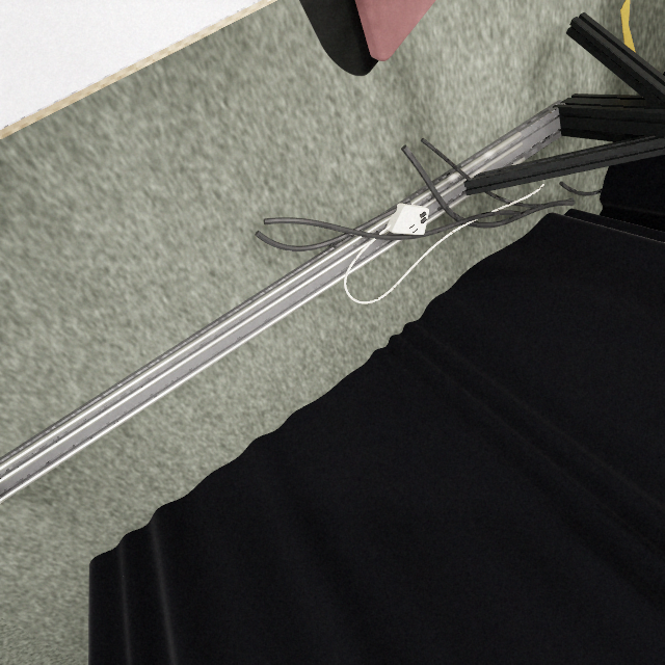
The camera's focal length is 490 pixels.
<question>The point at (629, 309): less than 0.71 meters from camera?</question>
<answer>no</answer>
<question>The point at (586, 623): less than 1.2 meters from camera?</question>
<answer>yes</answer>
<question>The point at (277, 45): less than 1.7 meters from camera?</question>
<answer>yes</answer>
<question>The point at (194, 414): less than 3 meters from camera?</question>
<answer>yes</answer>
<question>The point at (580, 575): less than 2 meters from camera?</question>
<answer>yes</answer>
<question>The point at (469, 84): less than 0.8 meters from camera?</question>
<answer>no</answer>
